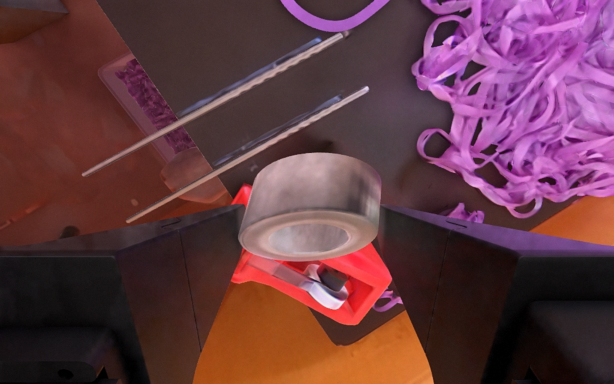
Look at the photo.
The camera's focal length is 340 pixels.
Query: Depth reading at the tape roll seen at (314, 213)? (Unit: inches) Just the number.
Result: 4
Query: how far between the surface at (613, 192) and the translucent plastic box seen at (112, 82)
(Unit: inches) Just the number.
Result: 36
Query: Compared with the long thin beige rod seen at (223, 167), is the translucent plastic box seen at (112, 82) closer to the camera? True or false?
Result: False.
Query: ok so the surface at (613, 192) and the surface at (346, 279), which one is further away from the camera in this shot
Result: surface at (613, 192)
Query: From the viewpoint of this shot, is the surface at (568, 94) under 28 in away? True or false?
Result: True.
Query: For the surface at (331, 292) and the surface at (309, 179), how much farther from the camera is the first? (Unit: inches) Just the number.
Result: 7
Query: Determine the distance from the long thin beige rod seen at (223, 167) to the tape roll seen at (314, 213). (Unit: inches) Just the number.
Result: 8
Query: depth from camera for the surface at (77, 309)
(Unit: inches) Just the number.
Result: 2
